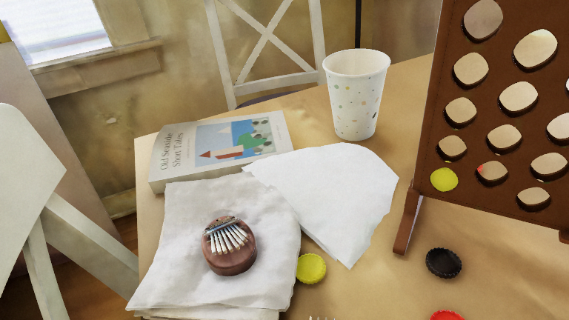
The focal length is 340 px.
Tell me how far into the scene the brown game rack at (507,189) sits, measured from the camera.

11.4 inches

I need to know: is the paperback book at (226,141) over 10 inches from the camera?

yes

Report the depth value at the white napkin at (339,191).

15.7 inches

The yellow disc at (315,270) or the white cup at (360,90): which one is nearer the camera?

the yellow disc

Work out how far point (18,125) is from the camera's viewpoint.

13.3 inches

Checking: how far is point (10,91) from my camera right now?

39.6 inches

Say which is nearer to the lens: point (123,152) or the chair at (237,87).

the chair at (237,87)

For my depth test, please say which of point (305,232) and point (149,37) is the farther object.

point (149,37)

